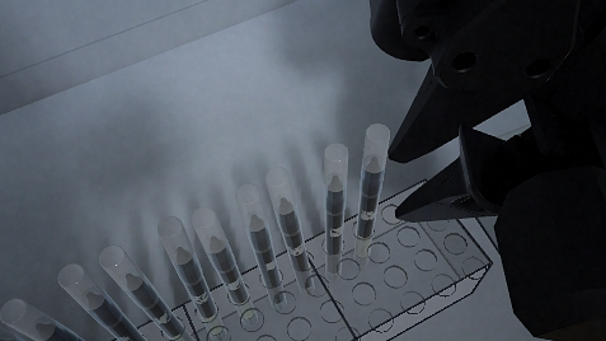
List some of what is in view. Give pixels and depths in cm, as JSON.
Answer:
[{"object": "pen", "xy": [372, 157], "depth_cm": 22.1}]

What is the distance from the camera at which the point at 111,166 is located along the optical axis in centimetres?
37.5

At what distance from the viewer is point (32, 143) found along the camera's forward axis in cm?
38.9

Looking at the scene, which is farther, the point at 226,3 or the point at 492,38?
the point at 226,3

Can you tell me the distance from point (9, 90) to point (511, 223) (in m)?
0.381

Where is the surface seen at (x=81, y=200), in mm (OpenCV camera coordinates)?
(-154, 21, 361)

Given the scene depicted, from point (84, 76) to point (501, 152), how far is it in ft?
1.127

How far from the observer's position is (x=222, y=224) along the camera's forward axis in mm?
345

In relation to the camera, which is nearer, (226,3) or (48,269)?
(48,269)

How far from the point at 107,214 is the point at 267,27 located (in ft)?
0.659

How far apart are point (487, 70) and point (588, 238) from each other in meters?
0.048

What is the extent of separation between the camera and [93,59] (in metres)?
0.407

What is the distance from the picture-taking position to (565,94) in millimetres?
157

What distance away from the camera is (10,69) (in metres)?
0.381

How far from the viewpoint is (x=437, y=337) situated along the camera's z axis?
30.0 cm

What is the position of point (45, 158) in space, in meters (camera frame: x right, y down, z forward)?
(-0.190, -0.009, 0.381)

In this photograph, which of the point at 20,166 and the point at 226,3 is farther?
the point at 226,3

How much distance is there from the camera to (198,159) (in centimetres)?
37.4
